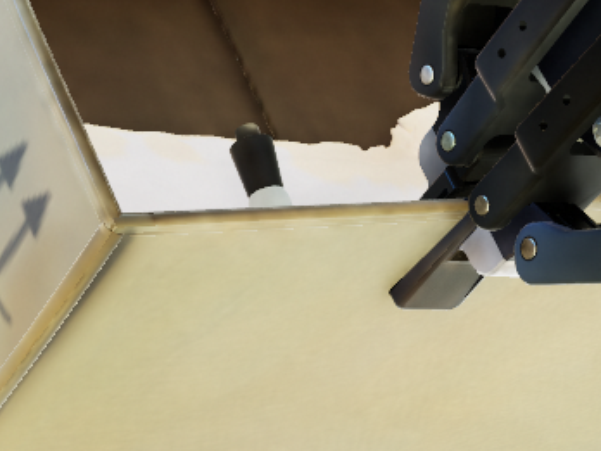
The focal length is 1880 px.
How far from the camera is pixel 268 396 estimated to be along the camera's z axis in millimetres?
503

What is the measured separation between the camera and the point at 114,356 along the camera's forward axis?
45.2cm

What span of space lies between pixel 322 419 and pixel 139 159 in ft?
0.805

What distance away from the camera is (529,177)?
43.1cm

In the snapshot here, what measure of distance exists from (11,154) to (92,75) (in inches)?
14.86

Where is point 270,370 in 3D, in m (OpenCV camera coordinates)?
(-0.008, 0.038, 0.490)

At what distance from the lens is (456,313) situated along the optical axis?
1.652ft

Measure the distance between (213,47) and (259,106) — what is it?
0.037 meters

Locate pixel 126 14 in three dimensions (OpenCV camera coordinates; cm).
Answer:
(-7.7, -9.4, 84.3)

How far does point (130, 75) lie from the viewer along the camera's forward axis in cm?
81.9

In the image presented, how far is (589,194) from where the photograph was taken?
447 mm

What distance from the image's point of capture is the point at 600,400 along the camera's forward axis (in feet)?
1.978

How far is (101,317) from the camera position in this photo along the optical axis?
432 mm

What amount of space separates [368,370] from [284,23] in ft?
1.300

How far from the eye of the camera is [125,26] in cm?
83.7

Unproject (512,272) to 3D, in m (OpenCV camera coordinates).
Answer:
(0.051, 0.011, 0.452)

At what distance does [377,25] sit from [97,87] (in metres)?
0.173
